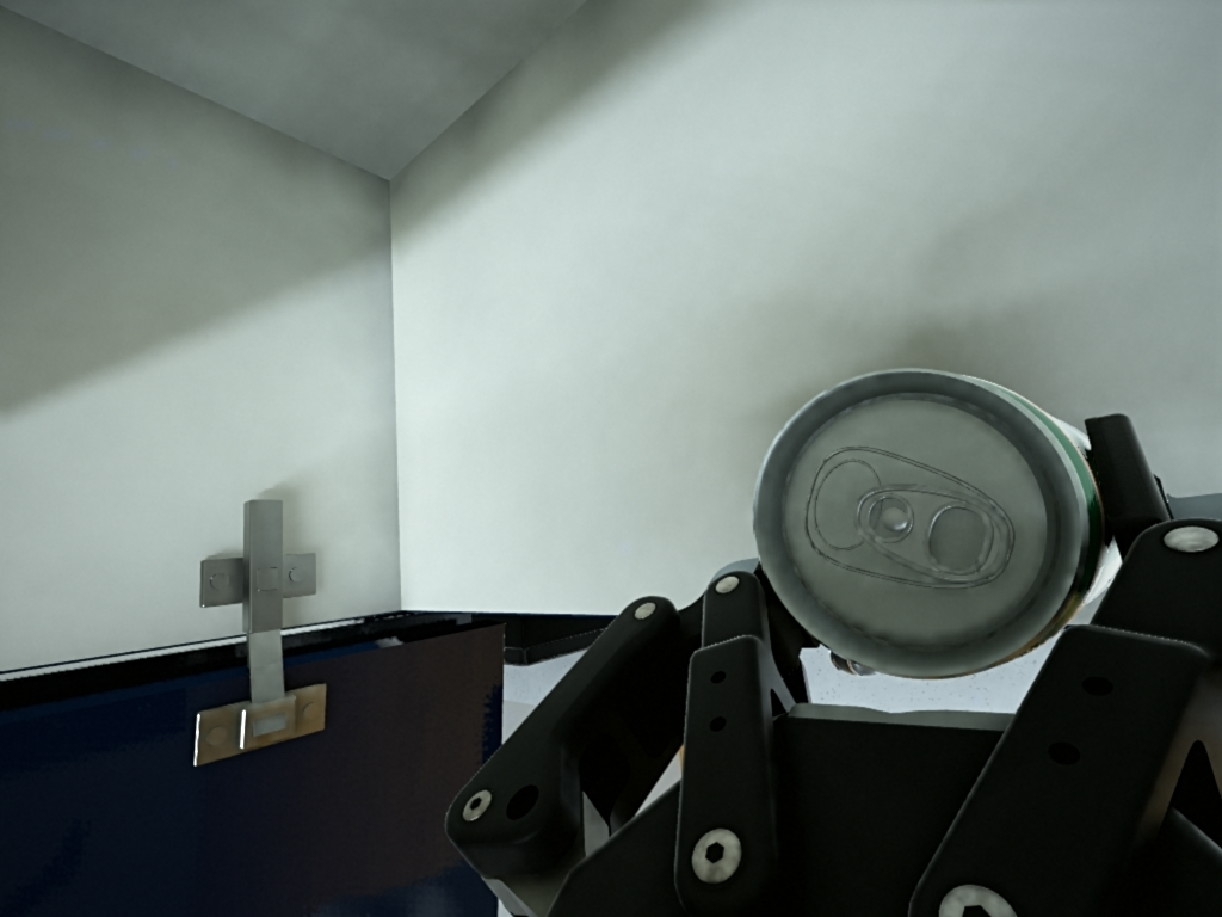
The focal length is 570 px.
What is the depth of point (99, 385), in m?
0.287
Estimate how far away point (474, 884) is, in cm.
40.4
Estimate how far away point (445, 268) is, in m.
0.377
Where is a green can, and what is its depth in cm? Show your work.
Location: (938, 534)
Edge pixels: (888, 369), (971, 674)
Apparent size = sqrt((971 - 888)^2 + (674 - 369)^2) = 316 px
Physical size: about 4.9 cm
Depth = focal length * physical size / apparent size = 570 * 4.9 / 316 = 8.8 cm
